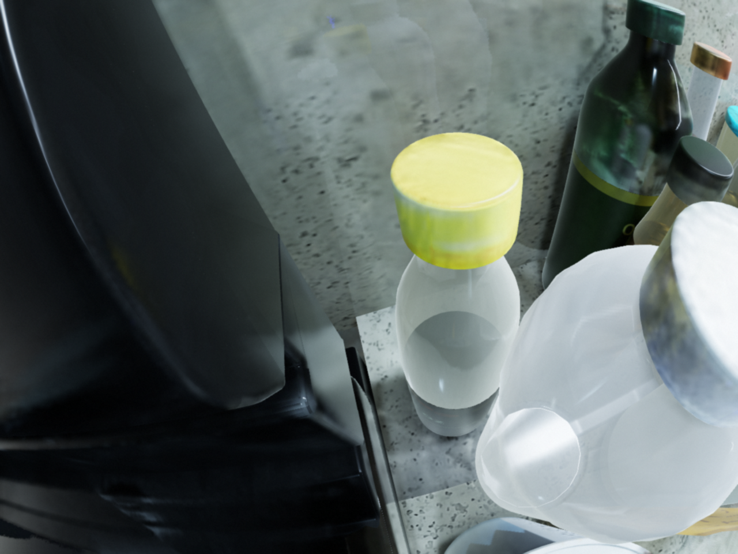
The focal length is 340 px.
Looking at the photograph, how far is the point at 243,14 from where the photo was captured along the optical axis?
0.107 metres

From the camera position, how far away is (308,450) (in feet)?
0.507

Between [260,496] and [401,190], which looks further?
[260,496]

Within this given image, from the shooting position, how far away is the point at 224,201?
0.088 m

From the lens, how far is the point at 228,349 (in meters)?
0.067

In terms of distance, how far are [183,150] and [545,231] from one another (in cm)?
26.9

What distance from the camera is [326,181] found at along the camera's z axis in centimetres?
18.5

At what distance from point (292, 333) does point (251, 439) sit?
0.173 ft

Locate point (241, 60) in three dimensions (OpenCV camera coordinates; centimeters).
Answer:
(-5.6, -9.6, 12.3)

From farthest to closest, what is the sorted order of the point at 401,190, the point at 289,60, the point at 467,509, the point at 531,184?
the point at 531,184
the point at 467,509
the point at 289,60
the point at 401,190

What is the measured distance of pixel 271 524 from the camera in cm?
15.4

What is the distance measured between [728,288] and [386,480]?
20.6 cm

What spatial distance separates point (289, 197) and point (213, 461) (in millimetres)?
152

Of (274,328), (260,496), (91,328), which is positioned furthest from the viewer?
(260,496)

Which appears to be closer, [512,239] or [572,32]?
[512,239]

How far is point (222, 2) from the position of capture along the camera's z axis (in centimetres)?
10.0

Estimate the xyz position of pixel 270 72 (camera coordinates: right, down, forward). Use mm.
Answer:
(-44, -92, 131)

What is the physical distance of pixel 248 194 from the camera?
0.110m

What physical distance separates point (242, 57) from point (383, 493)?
9.06 inches

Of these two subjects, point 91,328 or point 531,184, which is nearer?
point 91,328

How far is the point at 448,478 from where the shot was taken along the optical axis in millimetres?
202

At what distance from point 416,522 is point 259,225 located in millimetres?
208

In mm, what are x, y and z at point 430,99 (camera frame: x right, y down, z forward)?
(31, -91, 157)
